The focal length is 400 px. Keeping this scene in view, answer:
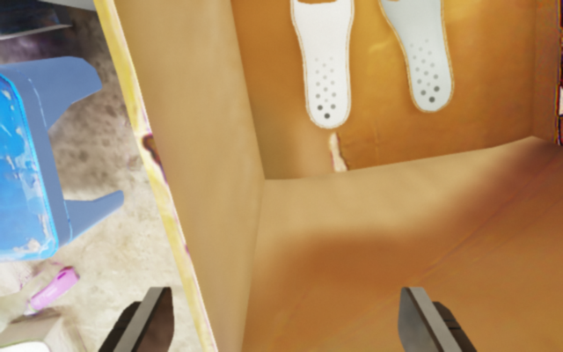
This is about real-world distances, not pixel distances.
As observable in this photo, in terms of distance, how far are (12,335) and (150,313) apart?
86.3 cm

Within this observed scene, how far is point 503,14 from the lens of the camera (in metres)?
0.551

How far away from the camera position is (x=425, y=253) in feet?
1.211

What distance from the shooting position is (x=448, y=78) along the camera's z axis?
0.537 meters

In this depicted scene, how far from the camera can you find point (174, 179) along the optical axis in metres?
0.197

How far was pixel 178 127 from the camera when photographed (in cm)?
22.0

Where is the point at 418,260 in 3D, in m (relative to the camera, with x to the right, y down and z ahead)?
(0.122, 0.076, 0.359)

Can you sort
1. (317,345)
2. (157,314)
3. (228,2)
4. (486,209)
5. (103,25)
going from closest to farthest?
(157,314) → (103,25) → (317,345) → (486,209) → (228,2)

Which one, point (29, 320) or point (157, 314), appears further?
point (29, 320)

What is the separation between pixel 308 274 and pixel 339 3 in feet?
1.253

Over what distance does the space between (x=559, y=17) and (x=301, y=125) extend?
14.01 inches

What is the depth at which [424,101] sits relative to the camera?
547mm

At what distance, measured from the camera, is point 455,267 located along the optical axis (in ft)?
1.109

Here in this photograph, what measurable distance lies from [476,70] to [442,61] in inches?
3.06

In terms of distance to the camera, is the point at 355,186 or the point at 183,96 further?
the point at 355,186

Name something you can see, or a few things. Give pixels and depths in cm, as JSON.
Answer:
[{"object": "purple bar", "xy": [38, 300], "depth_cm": 80.5}]

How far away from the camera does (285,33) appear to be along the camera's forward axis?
0.569 m

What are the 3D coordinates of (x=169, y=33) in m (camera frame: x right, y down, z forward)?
(-0.066, -0.085, 0.238)
